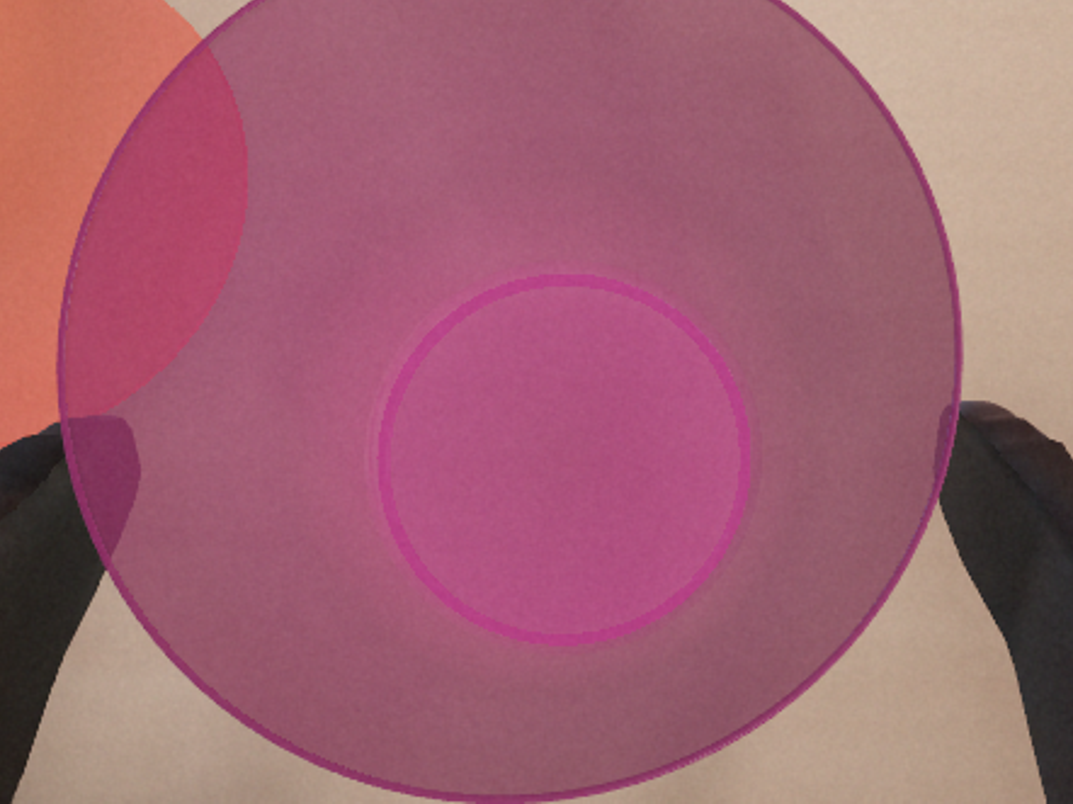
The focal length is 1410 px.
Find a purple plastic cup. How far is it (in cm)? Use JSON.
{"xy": [688, 404], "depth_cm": 20.2}
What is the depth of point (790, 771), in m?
0.193
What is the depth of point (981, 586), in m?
0.133
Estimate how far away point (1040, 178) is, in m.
0.209
